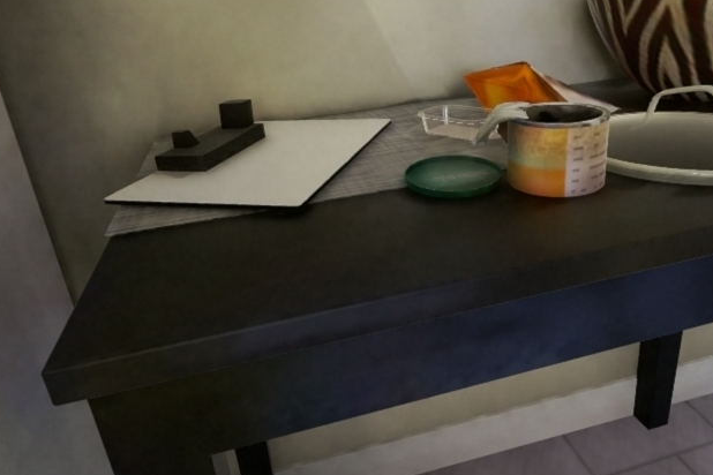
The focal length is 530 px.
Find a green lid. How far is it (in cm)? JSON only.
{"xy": [460, 167], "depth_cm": 50.0}
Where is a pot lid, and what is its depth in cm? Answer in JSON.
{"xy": [710, 140], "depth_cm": 46.3}
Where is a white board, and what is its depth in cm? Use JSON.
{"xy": [217, 179], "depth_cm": 51.9}
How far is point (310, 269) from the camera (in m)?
0.35
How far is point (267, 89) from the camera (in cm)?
75.1
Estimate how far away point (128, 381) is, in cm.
28.5
